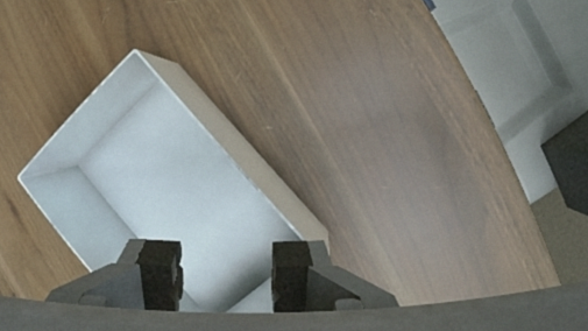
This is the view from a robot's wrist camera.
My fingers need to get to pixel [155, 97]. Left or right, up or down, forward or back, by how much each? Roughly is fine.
0.06 meters to the left / 0.02 meters up / 0.20 meters forward
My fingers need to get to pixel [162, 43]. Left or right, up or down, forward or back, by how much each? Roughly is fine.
0.06 meters to the left / 0.05 meters up / 0.21 meters forward
